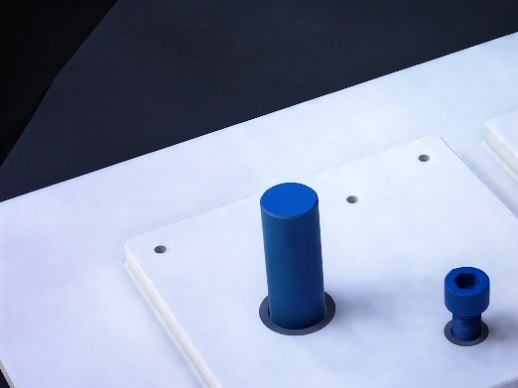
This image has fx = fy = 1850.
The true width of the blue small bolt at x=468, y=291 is 12 mm.
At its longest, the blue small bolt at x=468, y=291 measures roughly 22 mm.
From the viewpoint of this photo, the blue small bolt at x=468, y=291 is 506 mm away.
